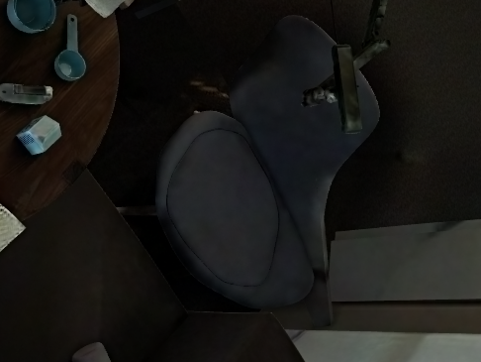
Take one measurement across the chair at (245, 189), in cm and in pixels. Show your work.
Actual size ≈ 84.9 cm
Opposite edges: (216, 291), (297, 15)
Size in the image = √((297 - 216)² + (291 - 15)²) = 288 px
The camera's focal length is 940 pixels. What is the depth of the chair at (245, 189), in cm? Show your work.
Distance from the camera = focal length × actual size / size in the image = 940 × 84.9 / 288 = 277.1 cm
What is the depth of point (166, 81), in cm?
335.7
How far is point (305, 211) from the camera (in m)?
2.978
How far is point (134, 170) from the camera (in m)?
3.221
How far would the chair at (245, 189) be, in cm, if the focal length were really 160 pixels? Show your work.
Distance from the camera = focal length × actual size / size in the image = 160 × 84.9 / 288 = 47.2 cm
